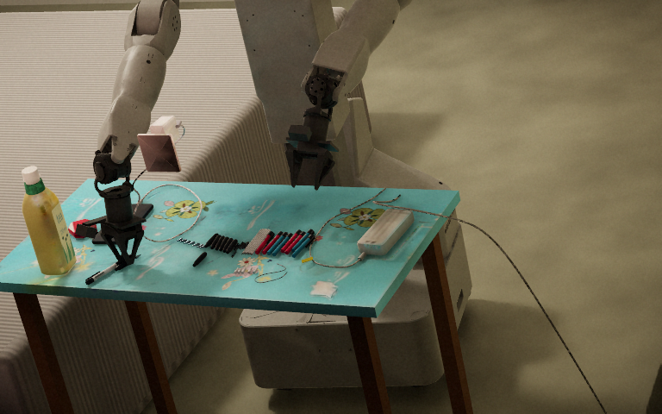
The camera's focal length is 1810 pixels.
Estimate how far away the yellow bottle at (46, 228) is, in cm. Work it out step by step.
Real size ≈ 21.8 cm
Edges: (33, 183), (61, 275)
Size in pixels = sqrt((61 - 33)^2 + (275 - 183)^2) = 96 px
Distance = focal length * real size / size in pixels = 1810 * 21.8 / 96 = 411.0 cm
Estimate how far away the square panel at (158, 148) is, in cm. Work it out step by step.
Real size ≈ 10.5 cm
Edges: (157, 120), (160, 171)
Size in pixels = sqrt((160 - 157)^2 + (171 - 120)^2) = 51 px
Distance = focal length * real size / size in pixels = 1810 * 10.5 / 51 = 372.6 cm
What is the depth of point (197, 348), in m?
4.958
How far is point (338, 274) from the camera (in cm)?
373.6
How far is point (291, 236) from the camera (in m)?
3.901
